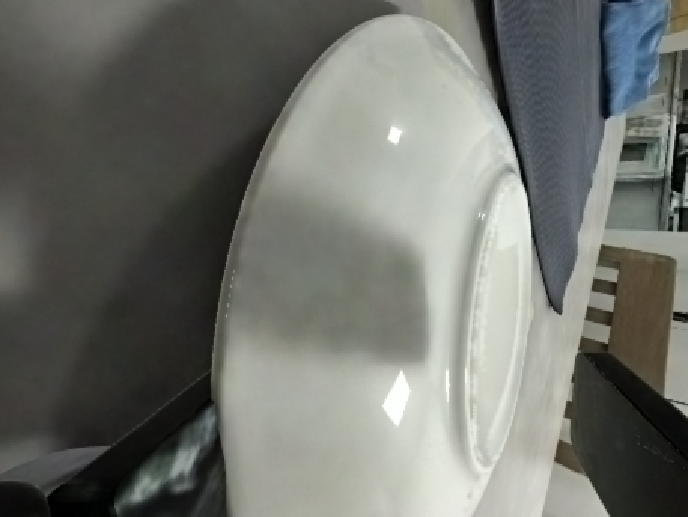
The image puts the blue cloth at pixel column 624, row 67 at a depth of 37.7 centimetres.
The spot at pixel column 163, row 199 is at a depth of 8.2 centimetres.
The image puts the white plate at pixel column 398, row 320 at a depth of 6.9 centimetres.
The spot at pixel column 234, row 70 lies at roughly 9.0 centimetres from the camera.
